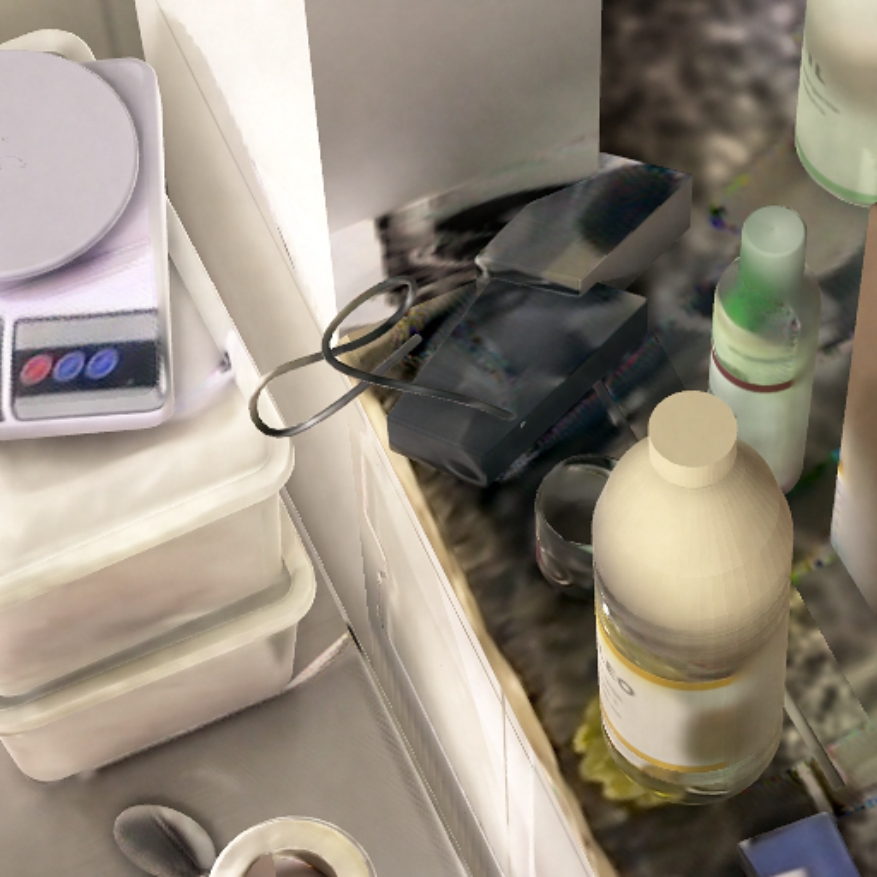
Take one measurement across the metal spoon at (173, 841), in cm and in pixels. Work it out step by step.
Real size ≈ 4.9 cm
Edges: (116, 841), (210, 841)
Apparent size = 210 - 116 = 94 px
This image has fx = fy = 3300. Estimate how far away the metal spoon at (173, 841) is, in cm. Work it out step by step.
Depth = focal length × real size / apparent size = 3300 × 4.9 / 94 = 172.0 cm
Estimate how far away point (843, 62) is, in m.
1.536
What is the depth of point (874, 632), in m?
1.513
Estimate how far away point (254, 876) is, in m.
1.422
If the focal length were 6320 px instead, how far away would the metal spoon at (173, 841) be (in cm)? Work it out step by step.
Depth = focal length × real size / apparent size = 6320 × 4.9 / 94 = 329.4 cm
